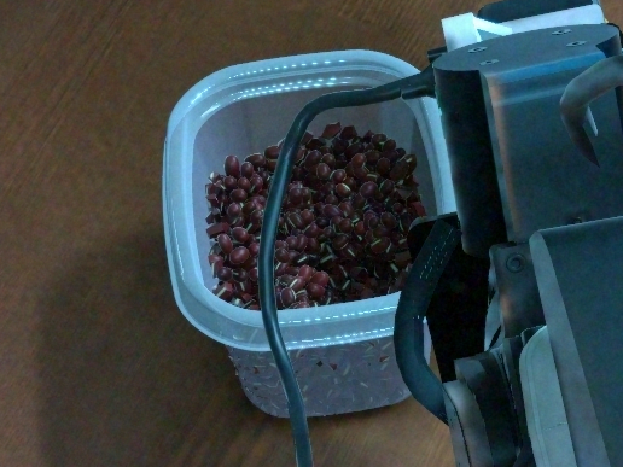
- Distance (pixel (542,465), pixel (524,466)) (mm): 18
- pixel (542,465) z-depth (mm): 693
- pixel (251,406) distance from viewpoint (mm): 1086
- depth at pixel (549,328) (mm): 528
